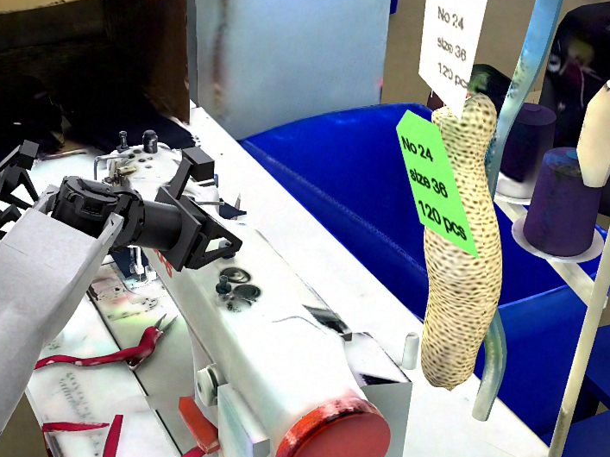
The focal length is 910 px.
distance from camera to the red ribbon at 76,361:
1.38 m
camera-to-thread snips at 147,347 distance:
1.40 m
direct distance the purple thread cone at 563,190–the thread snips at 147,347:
0.68 m
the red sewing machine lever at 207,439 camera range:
1.15 m
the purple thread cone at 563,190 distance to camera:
1.08 m
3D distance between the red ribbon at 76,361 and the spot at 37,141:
0.67 m
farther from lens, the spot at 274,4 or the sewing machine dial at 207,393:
the spot at 274,4
